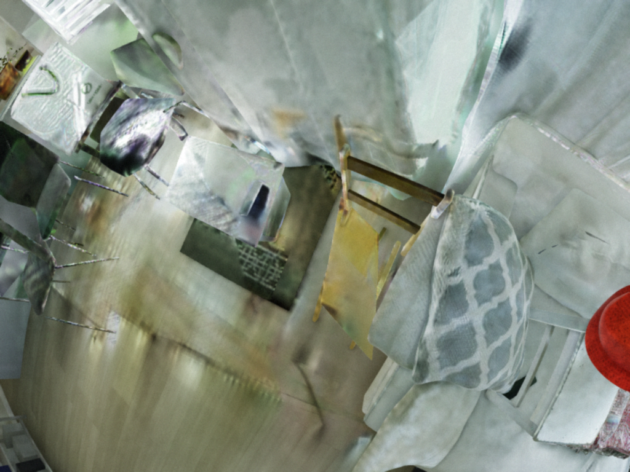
Input: Compute the norm of the vector from the white wooden furniture at pixel column 592, row 396 to the yellow chair at pixel column 352, row 268. Answer in cm. Format: JSON
Output: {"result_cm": 80.5}
Input: Check the photo: how much farther is the pale grey box at pixel column 249, row 195 than the yellow chair at pixel column 352, row 268? Answer in cm. Format: JSON
Output: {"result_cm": 13.7}
Input: More than 30 centimeters between the camera and the white wooden furniture at pixel column 592, row 396? Format: JSON
Output: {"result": true}
Input: Which of the spot at column 390, row 219 and the spot at column 244, row 276 is at the front, depth-wise? Format: JSON
Output: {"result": "spot at column 390, row 219"}
Input: Now find how far the pale grey box at pixel column 249, row 195 is from the spot at column 307, row 239. Answer in cm. Format: JSON
Output: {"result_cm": 38.1}
Input: What's the difference between how far the spot at column 207, row 216 is and how far the spot at column 403, row 294 is from the camera? Answer in cm. Format: JSON
Output: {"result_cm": 49.2}
Input: Of the spot at column 307, row 239 and the spot at column 531, row 373, which has the smaller depth? Format: JSON
Output: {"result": "spot at column 531, row 373"}
Input: From the camera, how far is the spot at column 239, row 208? Answer in cm. Format: JSON
Output: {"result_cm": 103.5}
